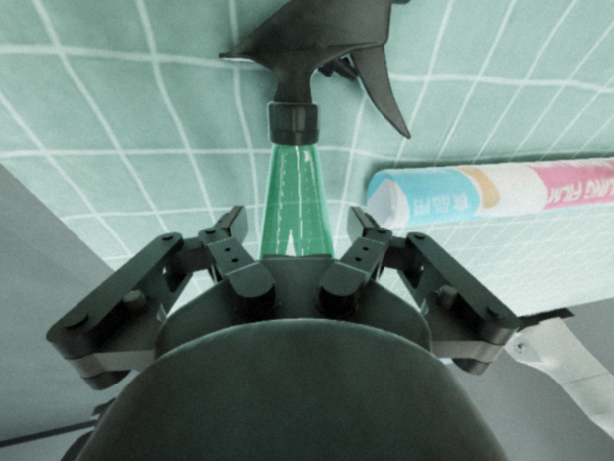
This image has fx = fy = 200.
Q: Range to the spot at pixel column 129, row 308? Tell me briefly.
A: About 6.8 cm from the camera.
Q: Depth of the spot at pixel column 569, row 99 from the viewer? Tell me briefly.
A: Around 15.6 cm.
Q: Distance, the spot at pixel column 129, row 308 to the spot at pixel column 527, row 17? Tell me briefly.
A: About 24.3 cm apart.
